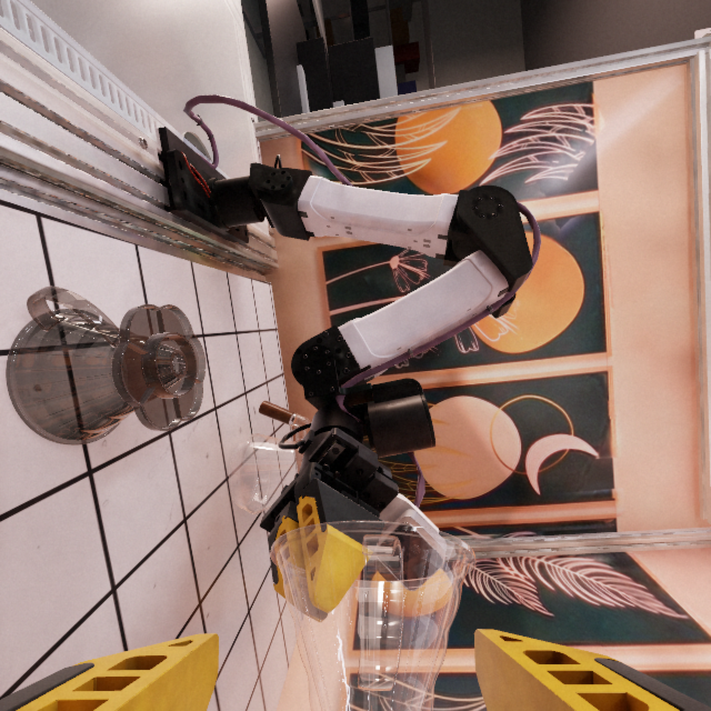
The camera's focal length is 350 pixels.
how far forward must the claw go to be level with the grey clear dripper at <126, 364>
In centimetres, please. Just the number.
11.0
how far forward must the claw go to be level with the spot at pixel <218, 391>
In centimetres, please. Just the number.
36.9
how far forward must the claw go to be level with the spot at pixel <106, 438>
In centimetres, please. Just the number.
17.9
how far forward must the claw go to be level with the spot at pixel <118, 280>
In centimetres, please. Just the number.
20.3
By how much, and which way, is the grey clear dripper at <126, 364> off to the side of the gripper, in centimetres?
left 14.8
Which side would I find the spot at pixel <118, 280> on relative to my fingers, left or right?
left
